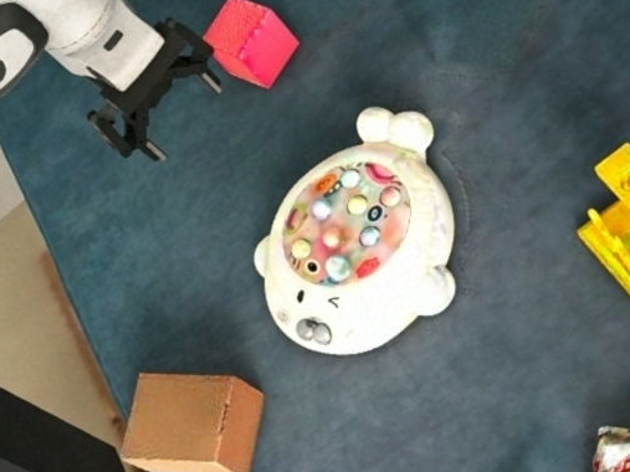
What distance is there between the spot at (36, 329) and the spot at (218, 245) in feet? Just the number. 2.9
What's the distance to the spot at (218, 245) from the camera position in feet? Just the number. 4.3
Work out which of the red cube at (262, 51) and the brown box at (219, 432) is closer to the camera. brown box
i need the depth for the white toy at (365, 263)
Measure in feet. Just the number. 3.8
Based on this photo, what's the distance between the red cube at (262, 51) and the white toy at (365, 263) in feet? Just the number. 1.1
